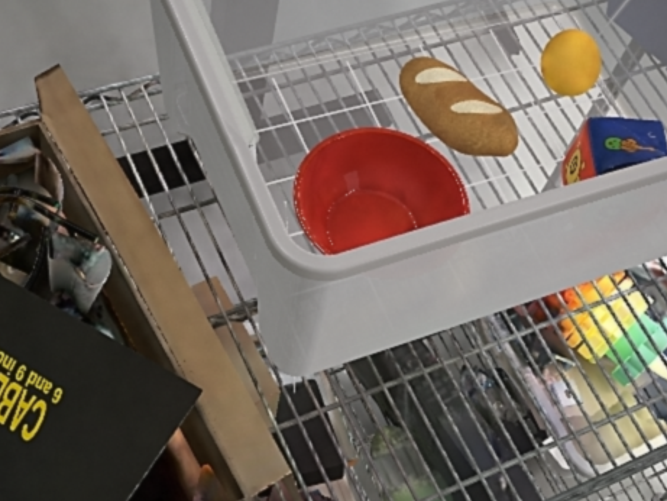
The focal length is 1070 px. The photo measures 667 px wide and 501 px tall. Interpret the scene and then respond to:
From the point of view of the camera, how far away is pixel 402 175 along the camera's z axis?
1012 mm

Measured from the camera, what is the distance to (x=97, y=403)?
62.4 cm

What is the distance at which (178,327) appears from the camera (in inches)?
27.81

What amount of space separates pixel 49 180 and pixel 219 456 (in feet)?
0.780

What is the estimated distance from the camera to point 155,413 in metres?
0.635

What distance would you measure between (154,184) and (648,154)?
966mm

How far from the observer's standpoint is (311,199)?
97.9 centimetres

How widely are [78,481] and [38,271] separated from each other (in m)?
0.161

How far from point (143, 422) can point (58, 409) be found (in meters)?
0.049

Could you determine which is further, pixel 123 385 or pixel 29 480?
pixel 123 385

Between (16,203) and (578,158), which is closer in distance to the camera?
(16,203)

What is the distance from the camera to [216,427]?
66.9cm

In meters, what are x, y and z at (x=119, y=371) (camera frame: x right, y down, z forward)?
(-0.128, 0.073, 0.644)

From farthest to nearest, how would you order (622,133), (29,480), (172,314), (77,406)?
(622,133) > (172,314) > (77,406) > (29,480)

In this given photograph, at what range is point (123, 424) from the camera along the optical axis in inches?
24.48

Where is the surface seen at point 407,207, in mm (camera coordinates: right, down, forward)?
(70, -40, 1013)

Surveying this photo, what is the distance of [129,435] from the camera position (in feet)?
2.031
